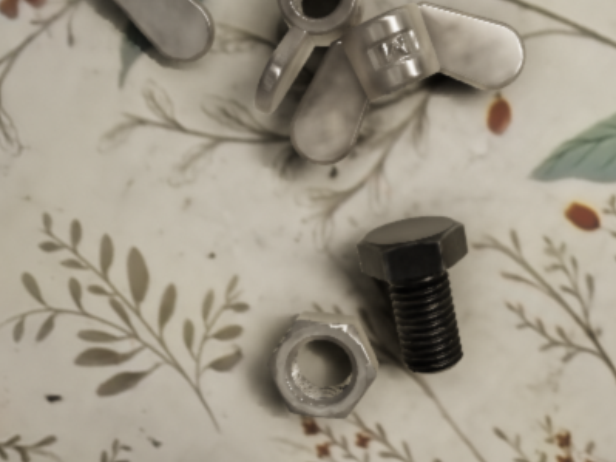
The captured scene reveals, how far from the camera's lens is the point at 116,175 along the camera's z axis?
21.1cm

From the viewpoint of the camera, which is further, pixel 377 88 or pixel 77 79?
pixel 77 79

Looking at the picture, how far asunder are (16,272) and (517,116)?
5.14 inches

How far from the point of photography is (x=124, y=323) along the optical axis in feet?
0.704

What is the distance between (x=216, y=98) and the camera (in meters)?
0.206

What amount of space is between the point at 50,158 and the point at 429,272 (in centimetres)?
9.9

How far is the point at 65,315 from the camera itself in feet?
0.709

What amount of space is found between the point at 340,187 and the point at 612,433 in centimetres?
9.0

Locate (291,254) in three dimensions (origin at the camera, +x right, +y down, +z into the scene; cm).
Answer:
(-0.4, 0.6, 20.7)

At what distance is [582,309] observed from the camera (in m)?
0.200

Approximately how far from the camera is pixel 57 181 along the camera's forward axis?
213 mm

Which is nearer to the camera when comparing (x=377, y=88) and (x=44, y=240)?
(x=377, y=88)

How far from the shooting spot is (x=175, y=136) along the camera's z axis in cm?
20.8

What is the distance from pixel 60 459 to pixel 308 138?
108mm

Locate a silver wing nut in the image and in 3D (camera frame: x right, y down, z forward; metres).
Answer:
[331,101], at (0.005, -0.029, 0.188)

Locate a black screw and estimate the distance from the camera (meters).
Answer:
(431, 329), 0.189 meters

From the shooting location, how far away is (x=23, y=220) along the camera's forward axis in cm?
21.5

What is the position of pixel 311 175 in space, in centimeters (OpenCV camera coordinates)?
(0.1, -1.3, 20.5)
